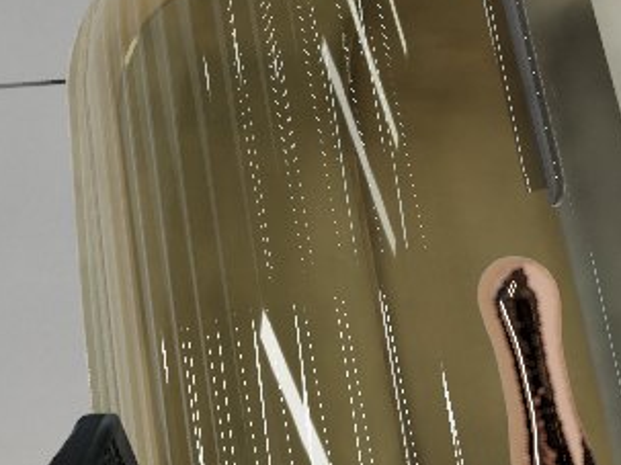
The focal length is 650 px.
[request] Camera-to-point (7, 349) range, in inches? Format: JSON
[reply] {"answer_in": 22.2}
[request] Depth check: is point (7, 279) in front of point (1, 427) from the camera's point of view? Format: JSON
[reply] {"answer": true}
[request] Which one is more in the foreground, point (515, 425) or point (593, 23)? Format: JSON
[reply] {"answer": "point (515, 425)"}
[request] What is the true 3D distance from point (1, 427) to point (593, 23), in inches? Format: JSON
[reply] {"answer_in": 22.8}
